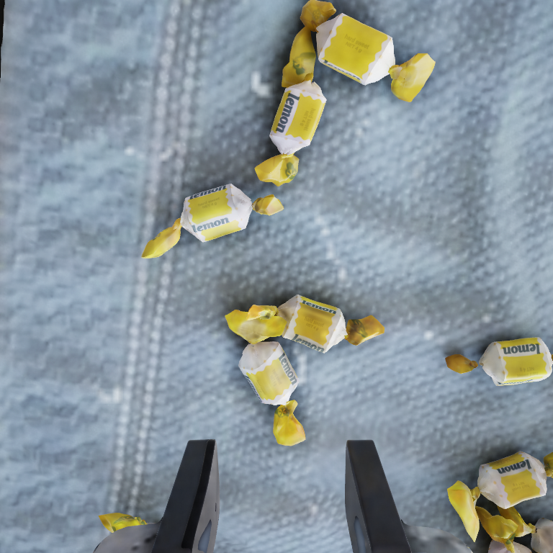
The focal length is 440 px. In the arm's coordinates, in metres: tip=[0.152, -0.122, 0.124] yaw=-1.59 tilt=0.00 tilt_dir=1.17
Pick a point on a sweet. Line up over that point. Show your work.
Sweet: at (301, 121)
Where the gripper would land: (279, 383)
Error right in the image ≈ 0.006 m
Error up in the image ≈ 0.092 m
Image right, in the arm's axes = (cos(yaw), sin(yaw)) = (cos(-1.59), sin(-1.59)) = (-0.019, -1.000)
Image up, in the arm's axes = (-sin(yaw), cos(yaw)) = (1.000, -0.019)
Move = error right × image right + error up × image up = 0.006 × (-0.019, -1.000) + 0.092 × (1.000, -0.019) = (0.092, -0.008) m
Target = tip + move = (0.152, -0.122) + (0.092, -0.008) = (0.244, -0.130) m
Length of the move = √(0.092² + (-0.008)²) = 0.092 m
Lined up before moving (within 0.02 m)? 0.092 ≥ 0.02, so no
